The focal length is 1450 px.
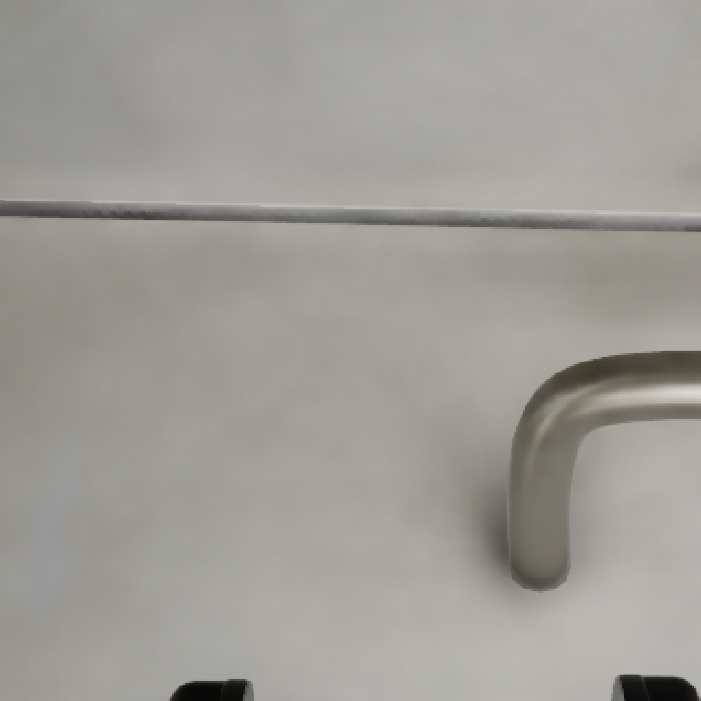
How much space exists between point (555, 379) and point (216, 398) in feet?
0.220

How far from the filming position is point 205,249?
242 mm

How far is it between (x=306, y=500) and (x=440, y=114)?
0.095 meters

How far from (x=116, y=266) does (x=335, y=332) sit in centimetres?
4.0

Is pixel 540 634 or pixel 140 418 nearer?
pixel 540 634

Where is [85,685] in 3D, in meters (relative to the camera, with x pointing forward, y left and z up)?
(0.179, 0.033, -0.041)

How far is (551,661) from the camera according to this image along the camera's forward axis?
0.577 ft

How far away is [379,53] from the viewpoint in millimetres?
283

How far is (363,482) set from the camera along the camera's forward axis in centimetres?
20.1

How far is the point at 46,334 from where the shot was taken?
229 millimetres

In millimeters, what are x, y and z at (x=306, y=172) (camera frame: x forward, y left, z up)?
(256, 7, 31)

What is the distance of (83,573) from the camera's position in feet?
0.632

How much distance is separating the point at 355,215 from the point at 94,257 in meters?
0.044

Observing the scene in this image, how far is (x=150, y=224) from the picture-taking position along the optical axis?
0.248m

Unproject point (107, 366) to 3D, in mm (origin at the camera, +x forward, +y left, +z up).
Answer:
(223, 37, -3)

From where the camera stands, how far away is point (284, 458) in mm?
206

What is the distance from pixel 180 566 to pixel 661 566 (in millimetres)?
64

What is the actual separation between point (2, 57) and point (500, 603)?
16.4cm

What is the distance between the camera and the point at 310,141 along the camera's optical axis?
0.863ft
